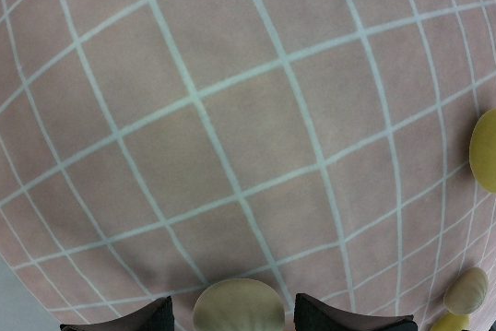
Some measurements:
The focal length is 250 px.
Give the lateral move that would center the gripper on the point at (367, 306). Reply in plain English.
To be in line with the point at (367, 306), the fingertips should slide 99 mm right.
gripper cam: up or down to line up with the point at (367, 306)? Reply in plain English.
To line up on the point at (367, 306), the camera view shows the gripper should go down.
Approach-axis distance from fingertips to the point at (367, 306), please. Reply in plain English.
The approach-axis offset between the TCP and the point at (367, 306) is 24 mm.
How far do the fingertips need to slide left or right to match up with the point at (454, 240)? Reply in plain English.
The side offset from the fingertips to the point at (454, 240) works out to 171 mm right.
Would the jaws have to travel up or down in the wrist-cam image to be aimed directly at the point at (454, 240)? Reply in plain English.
In image space, the end effector points at the point at (454, 240) after moving up.
